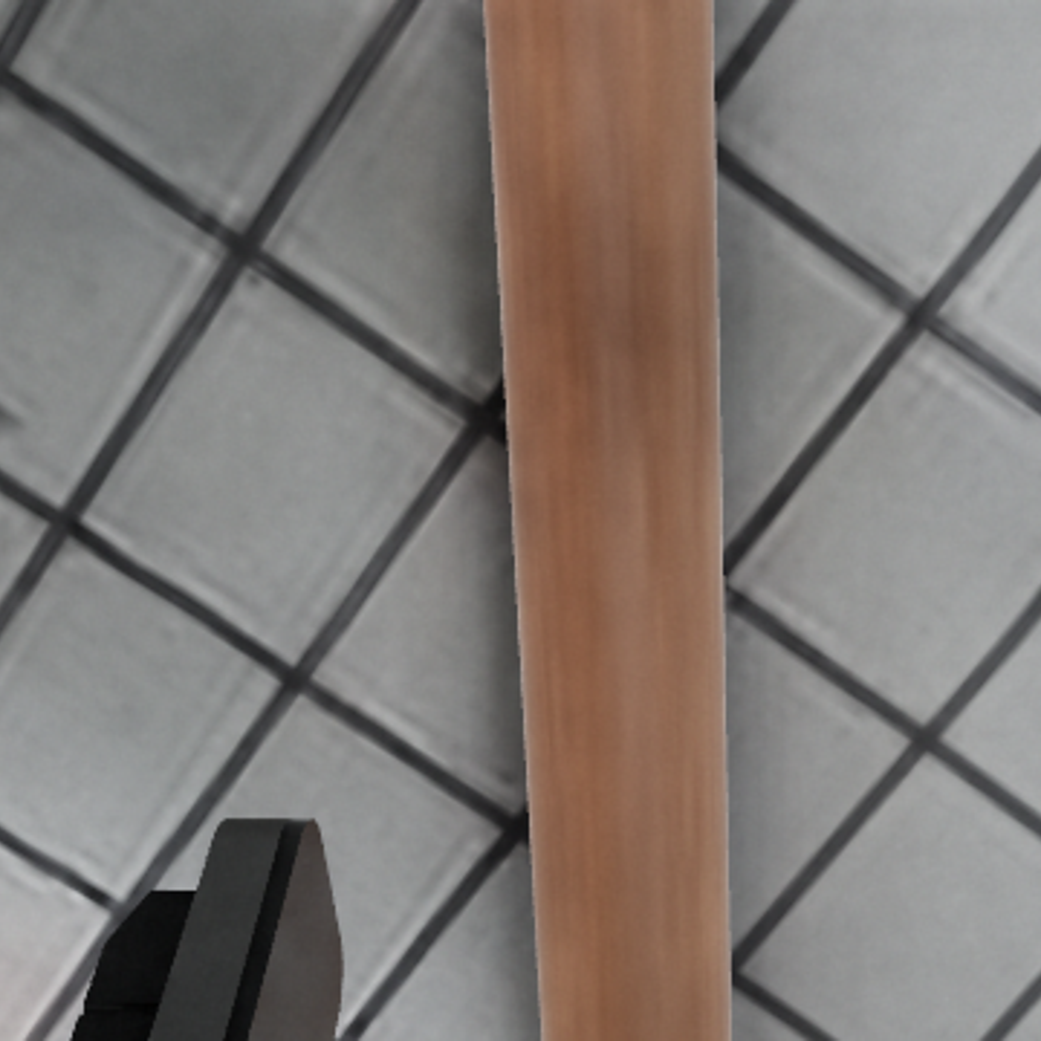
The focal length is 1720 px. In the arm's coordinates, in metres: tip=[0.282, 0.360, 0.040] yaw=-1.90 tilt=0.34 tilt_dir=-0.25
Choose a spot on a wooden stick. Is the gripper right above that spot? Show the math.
Wooden stick: pixel (623, 759)
Spot straight below the gripper: (718, 566)
Offset right in the image ≈ -0.012 m
Offset up in the image ≈ -0.022 m
Image right, in the arm's axes = (cos(yaw), sin(yaw)) = (cos(-1.90), sin(-1.90)) = (-0.323, -0.946)
Image up, in the arm's axes = (-sin(yaw), cos(yaw)) = (0.946, -0.323)
Move = offset right × image right + offset up × image up = -0.012 × (-0.323, -0.946) + (-0.022) × (0.946, -0.323) = (-0.017, 0.018) m
New position = tip + move = (0.282, 0.360) + (-0.017, 0.018) = (0.265, 0.378) m
Distance to move = √((-0.017)² + 0.018²) = 0.025 m
Lined up (within 0.02 m)? 0.025 ≥ 0.02, so no
